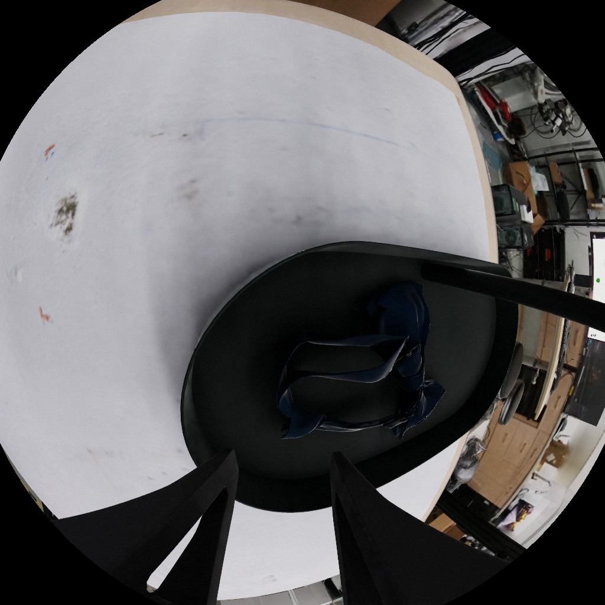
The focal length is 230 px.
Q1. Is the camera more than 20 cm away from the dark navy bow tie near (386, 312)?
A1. no

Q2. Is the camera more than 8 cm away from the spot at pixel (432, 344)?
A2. yes

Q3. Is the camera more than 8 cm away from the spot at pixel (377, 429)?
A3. yes

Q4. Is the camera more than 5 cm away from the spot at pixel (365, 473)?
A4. yes

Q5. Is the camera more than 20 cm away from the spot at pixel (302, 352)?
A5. no

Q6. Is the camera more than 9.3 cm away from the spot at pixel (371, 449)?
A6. yes

